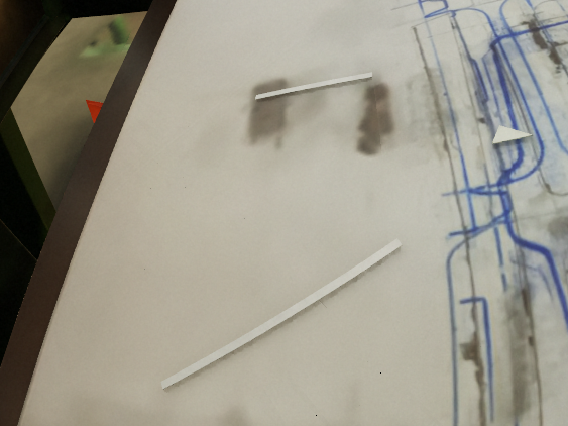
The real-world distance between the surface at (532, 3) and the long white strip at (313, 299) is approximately 6.2 in.
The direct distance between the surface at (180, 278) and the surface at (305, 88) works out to 3.8 in.
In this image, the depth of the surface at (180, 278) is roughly 6.9 in.
